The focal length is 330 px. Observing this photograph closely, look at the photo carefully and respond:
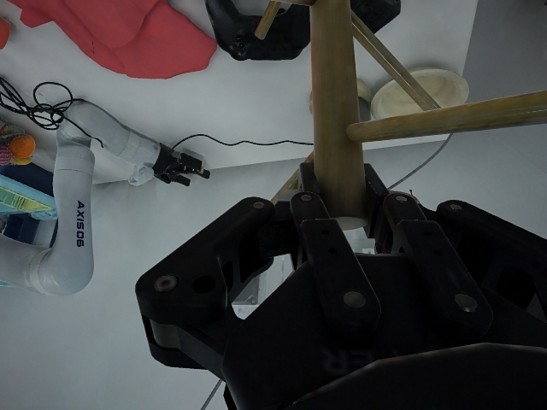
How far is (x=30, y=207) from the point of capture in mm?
1066

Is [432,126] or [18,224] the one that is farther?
[18,224]

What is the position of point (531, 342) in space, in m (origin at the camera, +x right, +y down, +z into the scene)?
(0.057, 0.031, 0.074)

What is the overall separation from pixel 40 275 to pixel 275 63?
56.0 cm

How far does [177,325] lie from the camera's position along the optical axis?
0.275 feet

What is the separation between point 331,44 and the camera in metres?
0.166

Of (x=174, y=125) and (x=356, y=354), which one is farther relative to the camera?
(x=174, y=125)

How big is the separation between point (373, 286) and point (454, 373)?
0.049 metres

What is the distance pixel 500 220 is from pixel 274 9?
23.0cm

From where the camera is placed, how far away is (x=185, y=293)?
0.082 meters

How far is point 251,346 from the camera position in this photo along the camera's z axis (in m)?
0.072

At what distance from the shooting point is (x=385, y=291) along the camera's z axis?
0.087 meters

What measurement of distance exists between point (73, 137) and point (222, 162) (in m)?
0.353

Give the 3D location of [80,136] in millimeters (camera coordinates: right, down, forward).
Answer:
(-412, -147, 706)

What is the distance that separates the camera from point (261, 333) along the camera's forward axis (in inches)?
2.95

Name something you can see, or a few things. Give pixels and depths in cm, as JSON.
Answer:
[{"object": "toy dish rack", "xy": [29, 204], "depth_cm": 107.2}, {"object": "wooden mug tree", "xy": [338, 123], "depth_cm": 15.0}]

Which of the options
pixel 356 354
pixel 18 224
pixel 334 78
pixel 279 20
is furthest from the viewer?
pixel 18 224

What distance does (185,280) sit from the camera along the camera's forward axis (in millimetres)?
86
